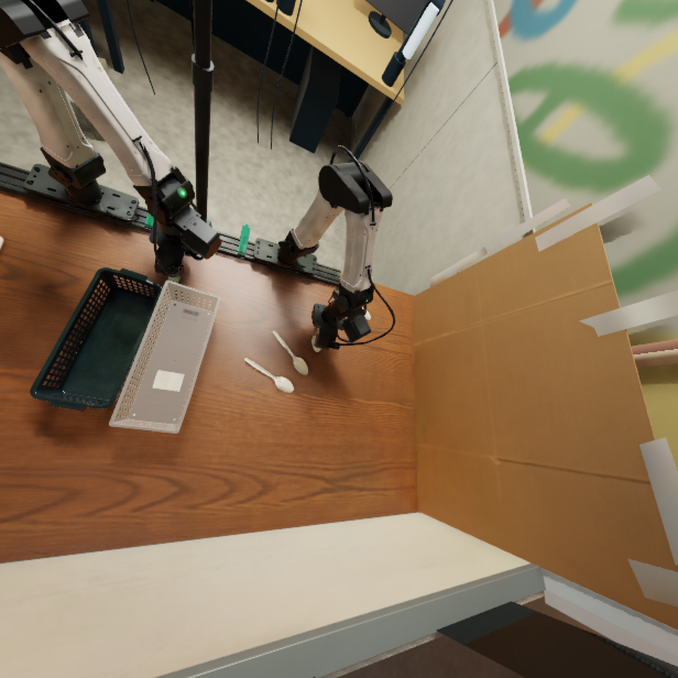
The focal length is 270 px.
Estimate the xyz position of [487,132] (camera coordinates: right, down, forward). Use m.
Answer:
(0.534, -0.747, 0.963)

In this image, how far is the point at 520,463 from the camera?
65.5cm

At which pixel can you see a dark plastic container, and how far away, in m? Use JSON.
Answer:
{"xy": [94, 360], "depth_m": 0.625}

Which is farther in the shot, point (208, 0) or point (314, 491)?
point (314, 491)

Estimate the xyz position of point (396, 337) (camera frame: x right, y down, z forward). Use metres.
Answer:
(0.225, -0.009, 1.047)

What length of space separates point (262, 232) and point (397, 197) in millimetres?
851

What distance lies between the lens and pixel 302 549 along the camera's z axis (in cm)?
61.3

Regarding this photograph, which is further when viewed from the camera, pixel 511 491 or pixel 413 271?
pixel 413 271

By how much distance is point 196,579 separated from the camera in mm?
485

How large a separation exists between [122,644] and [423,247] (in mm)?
1313

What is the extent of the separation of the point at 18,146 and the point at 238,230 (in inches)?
38.52

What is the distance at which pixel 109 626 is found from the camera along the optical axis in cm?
37.2

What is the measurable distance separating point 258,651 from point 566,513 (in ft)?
2.021

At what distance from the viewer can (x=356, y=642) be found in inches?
15.20

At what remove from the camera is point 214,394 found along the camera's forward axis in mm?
721

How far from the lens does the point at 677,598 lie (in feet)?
1.379

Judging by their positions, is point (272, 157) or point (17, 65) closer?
point (17, 65)

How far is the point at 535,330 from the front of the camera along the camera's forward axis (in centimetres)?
67.6

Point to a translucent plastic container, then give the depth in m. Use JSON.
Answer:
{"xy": [164, 375], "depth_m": 0.677}
